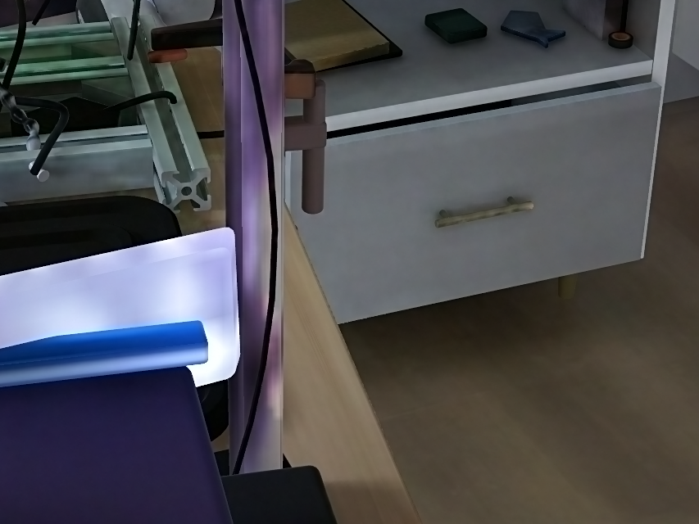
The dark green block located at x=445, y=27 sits 2.45 m from the camera.
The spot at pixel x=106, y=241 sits 1.39 m from the camera.
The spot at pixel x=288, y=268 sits 1.39 m from the camera.
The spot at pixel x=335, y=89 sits 2.33 m from the camera.
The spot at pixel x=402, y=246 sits 2.37 m from the camera.
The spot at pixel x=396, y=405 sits 2.44 m from the camera.
